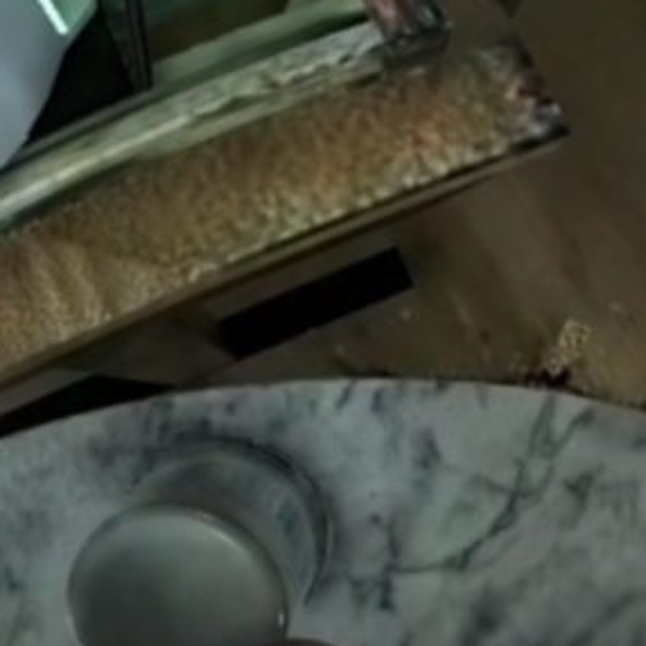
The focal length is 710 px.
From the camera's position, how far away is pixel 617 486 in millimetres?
314

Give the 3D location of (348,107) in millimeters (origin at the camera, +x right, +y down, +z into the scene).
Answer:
(14, -113, 360)

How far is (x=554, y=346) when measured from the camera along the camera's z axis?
3.334 ft

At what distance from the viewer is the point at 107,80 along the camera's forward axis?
31.2 centimetres

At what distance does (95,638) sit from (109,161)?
223 mm

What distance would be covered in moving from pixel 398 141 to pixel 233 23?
0.367 ft

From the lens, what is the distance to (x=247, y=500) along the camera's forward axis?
0.22m

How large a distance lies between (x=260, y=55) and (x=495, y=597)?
0.28 meters

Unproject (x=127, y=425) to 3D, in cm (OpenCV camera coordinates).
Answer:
(-8.9, 4.7, 31.1)

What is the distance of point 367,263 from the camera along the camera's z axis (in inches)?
37.15

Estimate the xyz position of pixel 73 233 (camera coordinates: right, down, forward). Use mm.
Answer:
(-128, -47, 348)

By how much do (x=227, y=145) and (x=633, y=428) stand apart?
0.811 ft

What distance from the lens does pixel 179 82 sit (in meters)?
0.33

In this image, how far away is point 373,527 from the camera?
0.31 m

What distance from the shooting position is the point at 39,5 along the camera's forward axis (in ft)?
0.91

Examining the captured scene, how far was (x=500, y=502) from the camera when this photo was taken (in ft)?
1.02

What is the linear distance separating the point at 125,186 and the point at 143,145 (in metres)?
0.03

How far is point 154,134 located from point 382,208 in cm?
12.2
